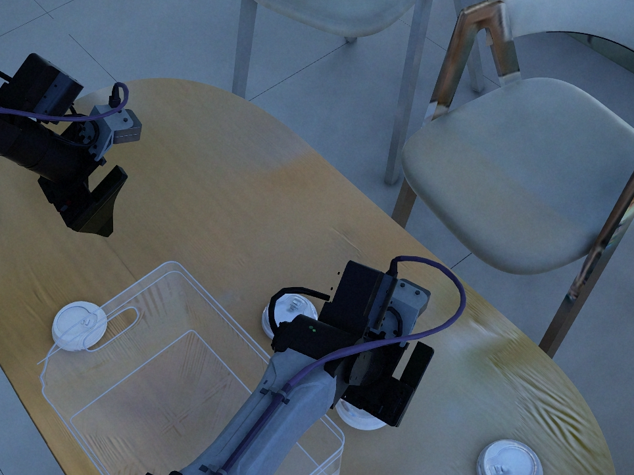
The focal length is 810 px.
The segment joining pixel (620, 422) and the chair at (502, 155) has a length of 0.61m.
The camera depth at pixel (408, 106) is 1.95m.
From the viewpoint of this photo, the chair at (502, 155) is 1.55m away.
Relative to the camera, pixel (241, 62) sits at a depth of 2.19m.
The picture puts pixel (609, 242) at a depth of 1.37m.
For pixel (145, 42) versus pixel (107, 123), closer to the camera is pixel (107, 123).
